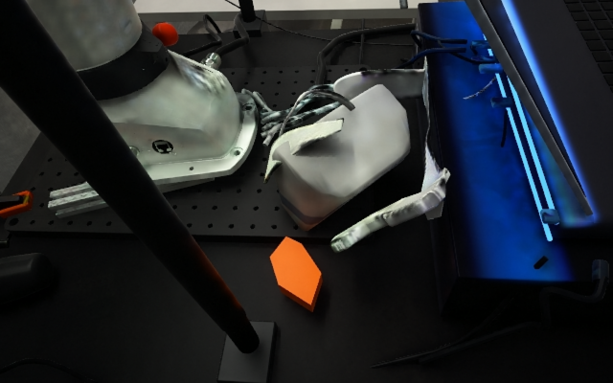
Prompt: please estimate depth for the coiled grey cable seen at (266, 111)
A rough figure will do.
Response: Maybe 0.55 metres.

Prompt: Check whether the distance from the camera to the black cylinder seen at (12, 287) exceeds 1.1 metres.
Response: No

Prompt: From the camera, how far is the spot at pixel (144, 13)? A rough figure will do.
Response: It's 1.05 metres away.

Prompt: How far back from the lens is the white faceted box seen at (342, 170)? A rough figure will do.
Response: It's roughly 0.41 metres from the lens.

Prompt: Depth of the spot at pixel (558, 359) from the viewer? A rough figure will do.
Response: Estimated at 0.39 metres.

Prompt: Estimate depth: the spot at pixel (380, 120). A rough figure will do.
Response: Close to 0.45 metres.

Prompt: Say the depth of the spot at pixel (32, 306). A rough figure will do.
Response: 0.47 metres, roughly.

